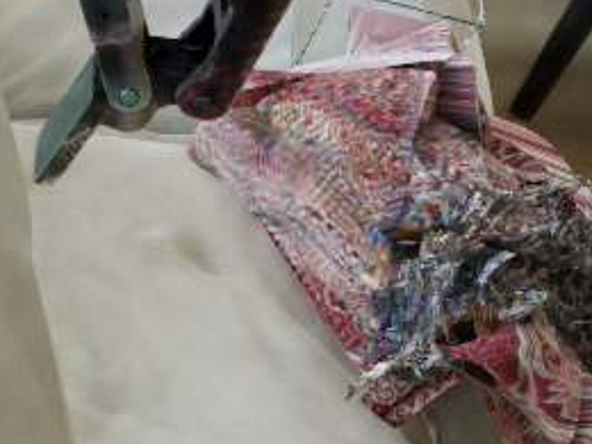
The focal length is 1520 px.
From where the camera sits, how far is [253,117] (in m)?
1.10

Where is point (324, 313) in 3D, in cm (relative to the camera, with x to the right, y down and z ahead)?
(1.9, 6.2, 104.3)

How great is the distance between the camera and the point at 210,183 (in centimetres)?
110.6

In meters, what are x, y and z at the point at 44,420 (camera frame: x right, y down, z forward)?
(-0.088, 0.070, 0.532)

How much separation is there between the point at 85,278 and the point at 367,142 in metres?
0.21

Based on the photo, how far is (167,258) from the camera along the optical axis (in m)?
1.00

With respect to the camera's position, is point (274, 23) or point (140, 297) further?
point (140, 297)

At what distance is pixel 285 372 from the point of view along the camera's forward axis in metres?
0.97

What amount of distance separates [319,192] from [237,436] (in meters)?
0.23

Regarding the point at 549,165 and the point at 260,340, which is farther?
the point at 549,165

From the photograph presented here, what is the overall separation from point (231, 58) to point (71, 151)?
2.21 inches

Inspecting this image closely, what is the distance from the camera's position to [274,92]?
107.4 centimetres

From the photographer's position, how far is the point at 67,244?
98.6cm

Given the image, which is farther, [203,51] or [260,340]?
[260,340]

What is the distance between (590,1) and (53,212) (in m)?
1.12

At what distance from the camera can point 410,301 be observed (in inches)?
36.94

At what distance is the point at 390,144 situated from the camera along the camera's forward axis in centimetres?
99.8
